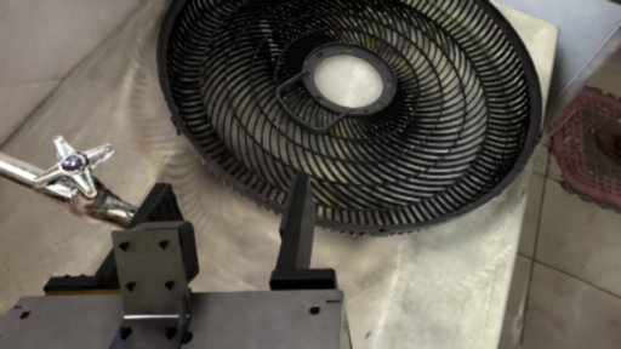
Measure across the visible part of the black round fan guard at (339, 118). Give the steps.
Real size: about 46.8 cm
Edges: (169, 118), (542, 118)
Apparent size = 542 - 169 = 373 px
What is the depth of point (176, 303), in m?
0.192
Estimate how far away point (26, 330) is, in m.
0.202
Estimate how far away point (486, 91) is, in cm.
73.1
